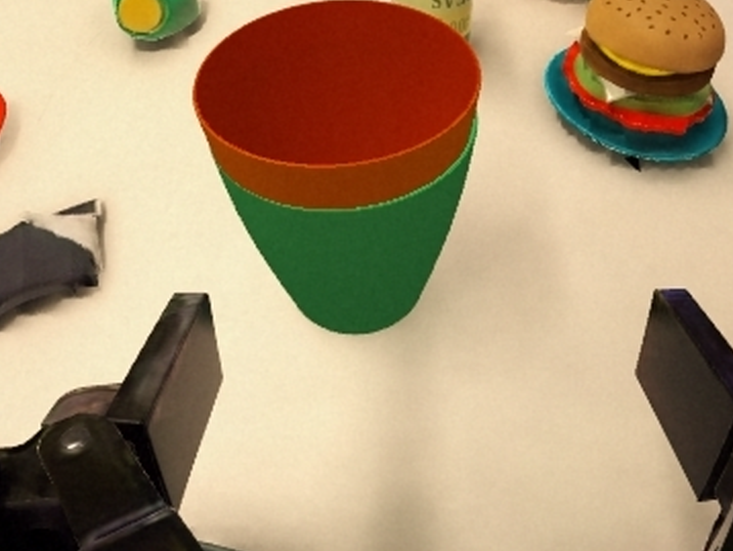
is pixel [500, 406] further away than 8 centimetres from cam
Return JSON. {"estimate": true}
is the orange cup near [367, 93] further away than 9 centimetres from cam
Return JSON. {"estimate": true}
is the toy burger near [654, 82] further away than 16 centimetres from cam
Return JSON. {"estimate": true}
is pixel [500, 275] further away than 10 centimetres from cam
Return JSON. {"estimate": true}
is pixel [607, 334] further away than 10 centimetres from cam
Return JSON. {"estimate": true}
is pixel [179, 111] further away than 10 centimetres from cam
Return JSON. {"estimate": true}
